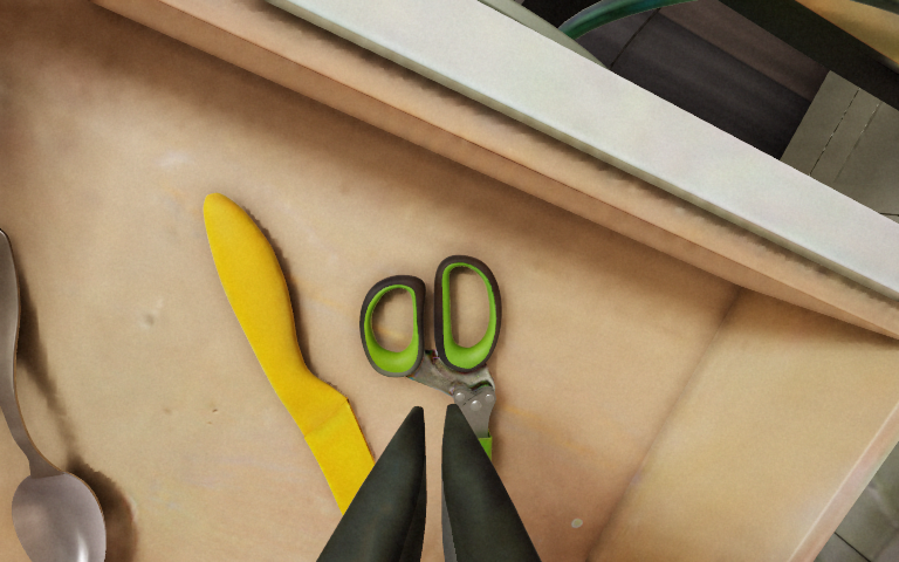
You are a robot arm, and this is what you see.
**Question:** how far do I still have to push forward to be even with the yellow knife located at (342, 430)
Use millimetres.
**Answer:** Approx. 111 mm.

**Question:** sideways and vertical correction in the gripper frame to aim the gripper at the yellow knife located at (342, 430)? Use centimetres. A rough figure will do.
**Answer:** Left by 6 cm; down by 10 cm.

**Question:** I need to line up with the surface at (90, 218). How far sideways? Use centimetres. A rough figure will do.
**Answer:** Left by 17 cm.

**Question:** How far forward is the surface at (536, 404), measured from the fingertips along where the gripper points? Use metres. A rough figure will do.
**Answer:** Approx. 0.13 m.

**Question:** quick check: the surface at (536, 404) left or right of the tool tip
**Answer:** Right.

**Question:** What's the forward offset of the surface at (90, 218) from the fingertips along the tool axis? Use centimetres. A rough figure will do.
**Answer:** Approx. 12 cm.

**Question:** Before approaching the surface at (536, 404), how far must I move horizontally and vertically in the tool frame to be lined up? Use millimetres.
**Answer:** Right by 58 mm; down by 97 mm.

